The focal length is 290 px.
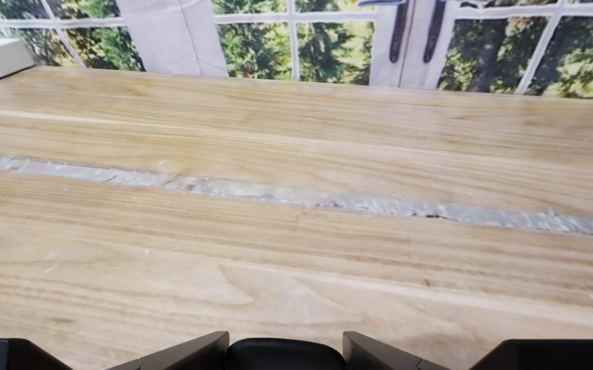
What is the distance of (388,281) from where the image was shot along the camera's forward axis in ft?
0.654

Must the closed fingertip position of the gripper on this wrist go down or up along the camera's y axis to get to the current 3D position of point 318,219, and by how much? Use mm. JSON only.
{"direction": "up", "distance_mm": 25}

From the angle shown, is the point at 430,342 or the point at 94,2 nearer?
the point at 430,342

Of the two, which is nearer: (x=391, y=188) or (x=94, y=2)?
(x=391, y=188)

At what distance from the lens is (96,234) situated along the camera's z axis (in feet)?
0.769

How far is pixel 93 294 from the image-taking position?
19.5 centimetres

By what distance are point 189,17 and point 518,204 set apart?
48.3cm

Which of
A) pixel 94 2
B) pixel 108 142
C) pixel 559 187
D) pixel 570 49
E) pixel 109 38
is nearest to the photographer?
pixel 559 187

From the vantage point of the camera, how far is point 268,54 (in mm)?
452

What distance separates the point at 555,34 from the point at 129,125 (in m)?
0.563

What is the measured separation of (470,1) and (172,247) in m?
0.446

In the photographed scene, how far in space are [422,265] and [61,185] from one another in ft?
1.094

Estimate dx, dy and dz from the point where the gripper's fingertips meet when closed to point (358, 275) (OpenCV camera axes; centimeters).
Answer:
(4.9, 1.0, 10.8)

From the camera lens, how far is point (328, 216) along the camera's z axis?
0.246 metres

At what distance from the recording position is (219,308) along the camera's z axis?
0.613ft

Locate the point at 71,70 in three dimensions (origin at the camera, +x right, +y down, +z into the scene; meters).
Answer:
(-0.403, -0.205, 0.515)

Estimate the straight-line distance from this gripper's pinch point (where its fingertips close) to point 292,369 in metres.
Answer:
0.009

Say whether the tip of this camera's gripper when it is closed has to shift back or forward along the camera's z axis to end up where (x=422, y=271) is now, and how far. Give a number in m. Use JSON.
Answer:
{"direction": "forward", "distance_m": 0.110}

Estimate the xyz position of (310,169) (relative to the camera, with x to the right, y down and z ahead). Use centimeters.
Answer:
(1.4, -1.6, 29.5)

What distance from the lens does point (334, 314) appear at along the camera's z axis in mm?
183

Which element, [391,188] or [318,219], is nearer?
[318,219]

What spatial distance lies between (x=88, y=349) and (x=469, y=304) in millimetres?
236

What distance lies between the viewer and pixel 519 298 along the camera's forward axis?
0.189m

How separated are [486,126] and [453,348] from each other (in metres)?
0.289

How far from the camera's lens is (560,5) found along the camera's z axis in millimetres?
355

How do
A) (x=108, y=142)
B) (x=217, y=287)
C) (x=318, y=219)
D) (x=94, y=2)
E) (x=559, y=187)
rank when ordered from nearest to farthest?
(x=217, y=287) → (x=318, y=219) → (x=559, y=187) → (x=108, y=142) → (x=94, y=2)

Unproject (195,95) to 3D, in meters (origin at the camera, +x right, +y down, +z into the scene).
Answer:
(-0.151, -0.134, 0.431)
